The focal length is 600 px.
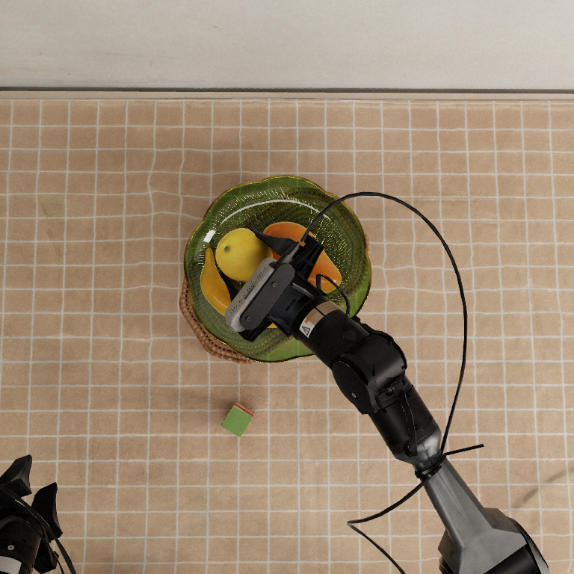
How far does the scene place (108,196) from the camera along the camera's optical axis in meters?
0.985

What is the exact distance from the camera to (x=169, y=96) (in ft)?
3.307

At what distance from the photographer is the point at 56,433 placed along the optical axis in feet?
3.101

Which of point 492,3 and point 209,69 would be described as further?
point 209,69

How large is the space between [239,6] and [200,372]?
540 millimetres

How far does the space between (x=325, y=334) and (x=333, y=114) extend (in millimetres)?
506

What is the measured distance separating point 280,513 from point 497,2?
0.794 meters

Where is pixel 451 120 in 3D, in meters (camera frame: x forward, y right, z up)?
(1.007, 0.277, 0.280)

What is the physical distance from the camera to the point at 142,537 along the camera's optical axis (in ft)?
3.056

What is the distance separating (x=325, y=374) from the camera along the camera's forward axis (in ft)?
3.154

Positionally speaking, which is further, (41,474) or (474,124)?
(474,124)

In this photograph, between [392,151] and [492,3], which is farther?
[392,151]

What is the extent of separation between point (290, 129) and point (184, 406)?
48.8 cm

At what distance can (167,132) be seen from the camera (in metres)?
0.996

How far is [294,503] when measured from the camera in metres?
0.940

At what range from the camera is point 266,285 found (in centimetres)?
61.6

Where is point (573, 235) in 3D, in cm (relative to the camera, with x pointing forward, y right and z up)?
(99.1, 47.6, 8.6)
